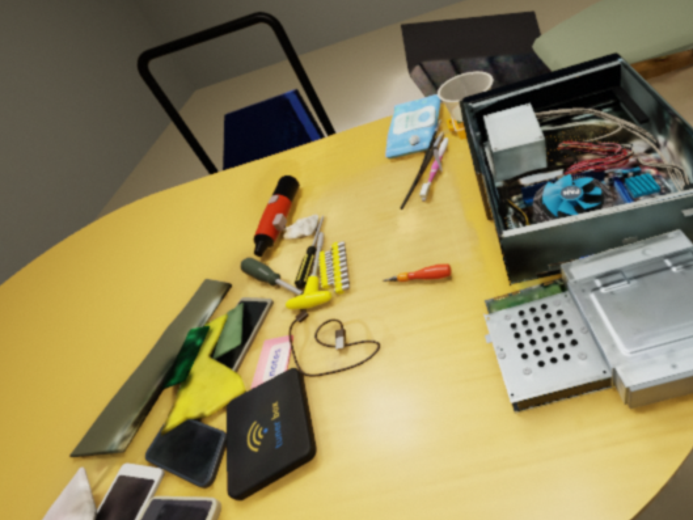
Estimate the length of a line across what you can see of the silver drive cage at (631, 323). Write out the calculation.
Physical span ≈ 17.7 cm
Endpoints: (612, 249), (652, 403)
Span in pixels = √((652 − 612)² + (403 − 249)²) = 159 px
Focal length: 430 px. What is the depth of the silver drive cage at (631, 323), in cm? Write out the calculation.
Depth = focal length × physical span ÷ span in pixels = 430 × 17.7 ÷ 159 = 47.9 cm
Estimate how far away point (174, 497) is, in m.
0.510
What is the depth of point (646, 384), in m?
0.411
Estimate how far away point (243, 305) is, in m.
0.711
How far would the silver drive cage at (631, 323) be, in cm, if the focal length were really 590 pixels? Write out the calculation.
Depth = focal length × physical span ÷ span in pixels = 590 × 17.7 ÷ 159 = 65.7 cm
